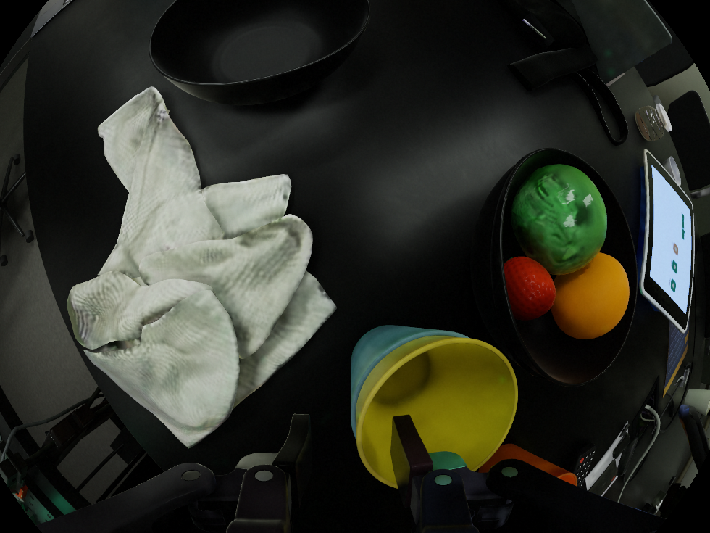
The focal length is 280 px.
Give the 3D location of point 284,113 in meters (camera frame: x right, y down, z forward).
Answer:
(-0.056, -0.123, 0.196)

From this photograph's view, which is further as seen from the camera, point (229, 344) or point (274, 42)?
point (274, 42)

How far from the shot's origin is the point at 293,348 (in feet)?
0.596

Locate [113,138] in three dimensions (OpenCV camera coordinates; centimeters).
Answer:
(-22.0, -11.9, 16.7)

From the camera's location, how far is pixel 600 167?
25.4cm

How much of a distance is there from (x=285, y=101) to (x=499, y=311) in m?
0.220

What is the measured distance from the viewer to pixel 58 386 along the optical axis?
708 millimetres

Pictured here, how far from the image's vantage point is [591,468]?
254mm

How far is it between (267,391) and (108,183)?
0.229 metres

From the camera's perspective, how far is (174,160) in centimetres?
17.3

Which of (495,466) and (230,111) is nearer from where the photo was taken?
(495,466)

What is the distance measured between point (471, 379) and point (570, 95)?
0.396 m

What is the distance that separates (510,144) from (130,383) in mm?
384

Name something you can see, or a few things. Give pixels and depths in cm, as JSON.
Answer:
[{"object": "black bowl", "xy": [480, 281], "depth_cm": 16.1}, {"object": "white cloth", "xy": [248, 298], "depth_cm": 16.1}, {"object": "black pouch", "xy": [574, 56], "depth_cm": 23.0}, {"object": "blue cup", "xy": [367, 360], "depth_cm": 12.9}, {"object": "green ball", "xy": [548, 198], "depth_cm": 14.5}, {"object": "tablet", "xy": [653, 256], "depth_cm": 23.4}]

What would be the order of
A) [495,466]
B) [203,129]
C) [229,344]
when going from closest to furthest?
[495,466] → [229,344] → [203,129]

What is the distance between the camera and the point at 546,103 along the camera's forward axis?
24.0cm

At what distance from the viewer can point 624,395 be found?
0.263 meters

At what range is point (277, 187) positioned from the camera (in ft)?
0.623
